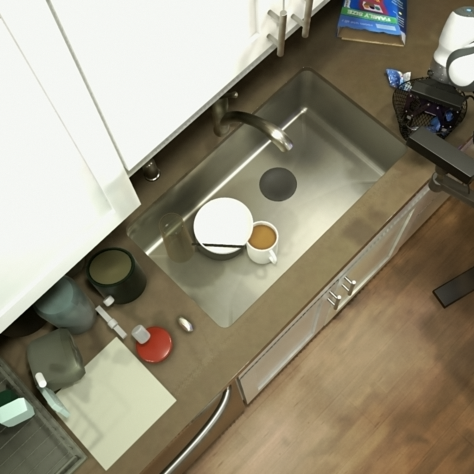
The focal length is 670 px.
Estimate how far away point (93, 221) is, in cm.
120.6
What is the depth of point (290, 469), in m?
2.381
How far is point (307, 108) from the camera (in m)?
2.090
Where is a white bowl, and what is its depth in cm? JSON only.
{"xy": [234, 220], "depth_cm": 184.7}
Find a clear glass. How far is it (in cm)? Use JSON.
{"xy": [174, 235], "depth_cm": 174.7}
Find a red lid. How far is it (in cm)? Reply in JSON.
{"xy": [157, 344], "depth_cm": 161.3}
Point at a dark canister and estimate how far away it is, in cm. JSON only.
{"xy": [115, 265], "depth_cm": 156.5}
